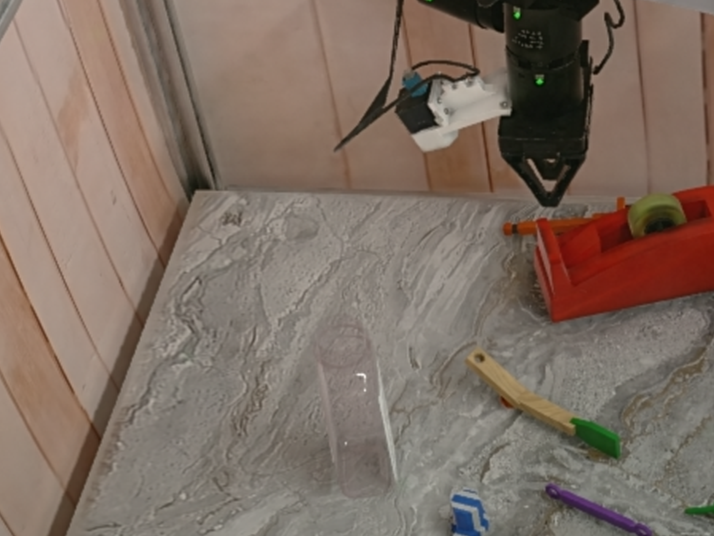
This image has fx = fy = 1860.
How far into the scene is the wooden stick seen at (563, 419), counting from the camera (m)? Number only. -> 1.36
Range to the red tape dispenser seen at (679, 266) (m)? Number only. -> 1.42
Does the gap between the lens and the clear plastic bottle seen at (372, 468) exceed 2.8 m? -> Nope.
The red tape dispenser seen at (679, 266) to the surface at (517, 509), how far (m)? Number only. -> 0.24
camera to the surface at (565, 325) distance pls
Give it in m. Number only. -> 1.44
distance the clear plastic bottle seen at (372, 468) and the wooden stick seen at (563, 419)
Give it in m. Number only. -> 0.15
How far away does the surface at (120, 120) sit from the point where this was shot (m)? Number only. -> 1.53
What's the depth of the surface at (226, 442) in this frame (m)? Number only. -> 1.41
